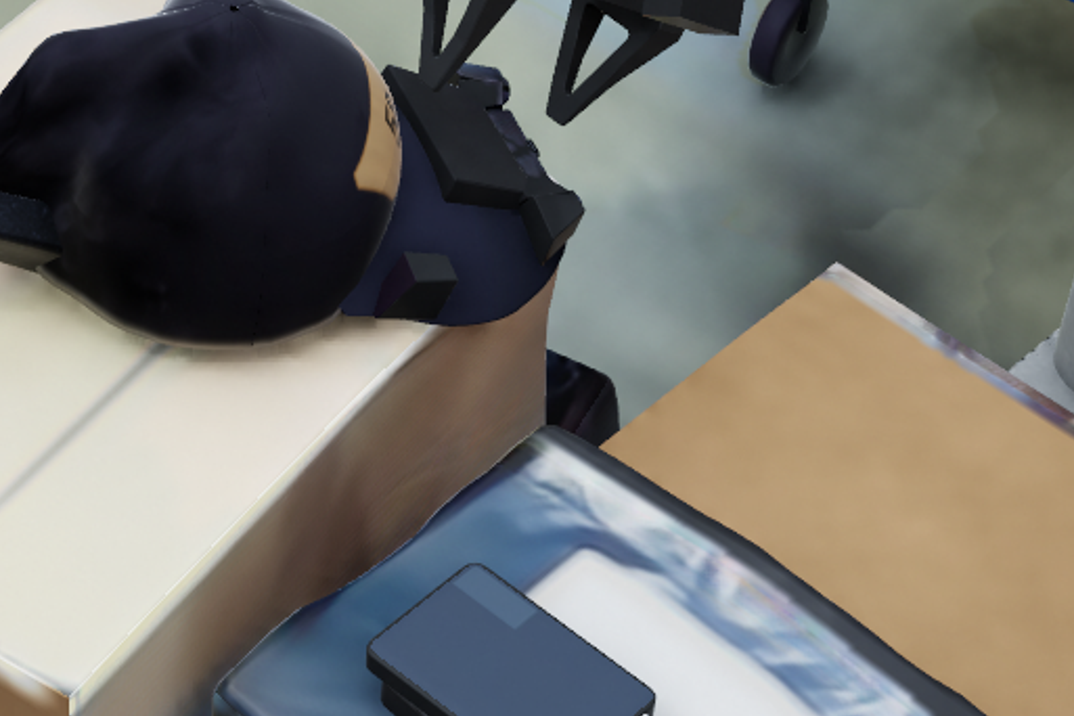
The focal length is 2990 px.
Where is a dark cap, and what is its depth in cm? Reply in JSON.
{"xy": [231, 151], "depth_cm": 131.9}
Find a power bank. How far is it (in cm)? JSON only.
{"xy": [499, 685], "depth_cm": 130.1}
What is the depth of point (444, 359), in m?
1.46
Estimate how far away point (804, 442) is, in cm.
154.4
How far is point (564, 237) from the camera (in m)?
1.48
